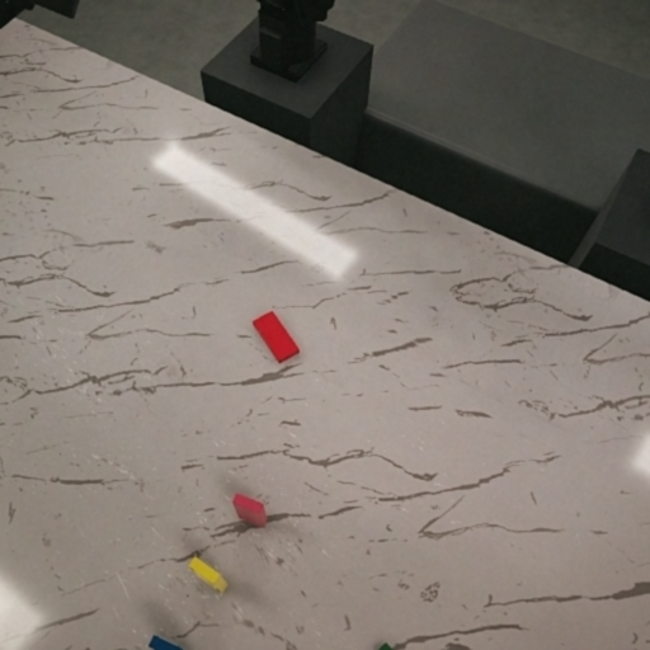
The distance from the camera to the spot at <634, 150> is 765 millimetres.
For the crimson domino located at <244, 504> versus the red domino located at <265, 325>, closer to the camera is the crimson domino.
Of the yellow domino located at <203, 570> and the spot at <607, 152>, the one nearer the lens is the yellow domino located at <203, 570>.
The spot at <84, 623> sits 411 millimetres from the camera.
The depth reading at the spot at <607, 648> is 411 millimetres.
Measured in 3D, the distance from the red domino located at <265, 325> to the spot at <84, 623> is 247 millimetres.
